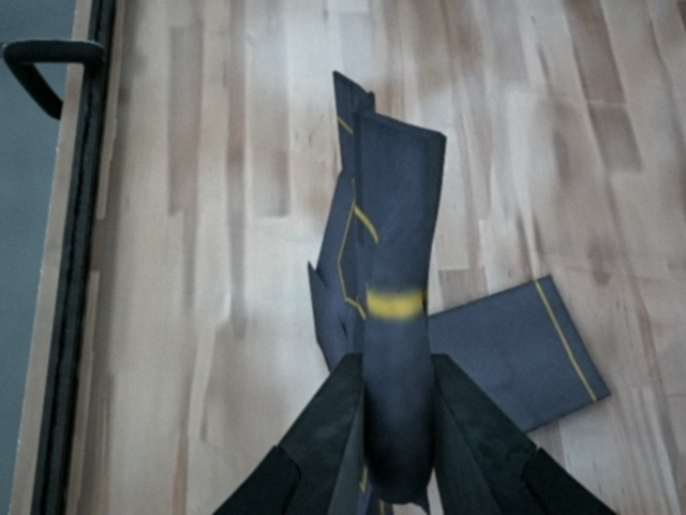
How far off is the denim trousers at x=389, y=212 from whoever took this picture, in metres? Looks like 0.121 metres.
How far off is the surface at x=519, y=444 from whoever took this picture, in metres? Looks like 0.087 metres.
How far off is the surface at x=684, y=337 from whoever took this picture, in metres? Looks like 0.539 metres.
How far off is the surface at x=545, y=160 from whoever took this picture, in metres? Looks like 0.605 metres.
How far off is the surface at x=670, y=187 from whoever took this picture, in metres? Looks like 0.593 metres.
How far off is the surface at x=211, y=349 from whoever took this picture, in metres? Looks like 0.541 metres.
